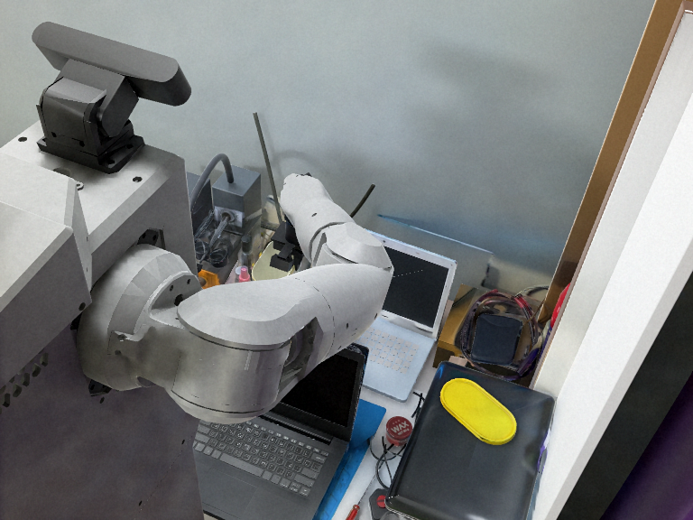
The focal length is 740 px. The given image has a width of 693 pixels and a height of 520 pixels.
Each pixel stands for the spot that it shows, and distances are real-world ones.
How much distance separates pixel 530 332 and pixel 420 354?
0.828 feet

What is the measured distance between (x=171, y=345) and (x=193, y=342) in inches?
1.01

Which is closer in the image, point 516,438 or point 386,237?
point 516,438

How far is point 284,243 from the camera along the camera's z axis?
1616mm

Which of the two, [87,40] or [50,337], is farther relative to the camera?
[87,40]

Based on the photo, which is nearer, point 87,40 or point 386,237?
point 87,40

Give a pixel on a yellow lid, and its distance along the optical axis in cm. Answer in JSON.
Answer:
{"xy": [478, 404], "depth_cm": 143.7}

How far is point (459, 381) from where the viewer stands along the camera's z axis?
1476 millimetres

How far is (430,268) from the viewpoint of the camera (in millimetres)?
1649

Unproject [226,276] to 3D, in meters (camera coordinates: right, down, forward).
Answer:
(-0.285, 0.040, 1.770)

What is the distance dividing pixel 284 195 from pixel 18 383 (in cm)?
85.2

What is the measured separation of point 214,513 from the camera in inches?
55.18

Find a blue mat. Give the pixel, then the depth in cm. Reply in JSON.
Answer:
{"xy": [365, 422], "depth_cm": 158.1}

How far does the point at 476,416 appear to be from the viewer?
1418 mm

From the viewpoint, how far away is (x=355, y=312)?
3.039ft

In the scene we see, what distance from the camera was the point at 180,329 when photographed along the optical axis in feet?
2.346

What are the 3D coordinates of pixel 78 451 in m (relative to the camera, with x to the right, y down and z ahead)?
(-0.288, 0.206, 0.796)

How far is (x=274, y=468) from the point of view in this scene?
57.98 inches

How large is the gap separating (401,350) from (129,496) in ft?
2.835

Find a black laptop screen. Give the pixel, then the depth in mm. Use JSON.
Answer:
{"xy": [328, 424], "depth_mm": 1522}

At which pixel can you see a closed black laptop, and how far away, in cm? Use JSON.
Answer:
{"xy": [434, 468], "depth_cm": 134.1}
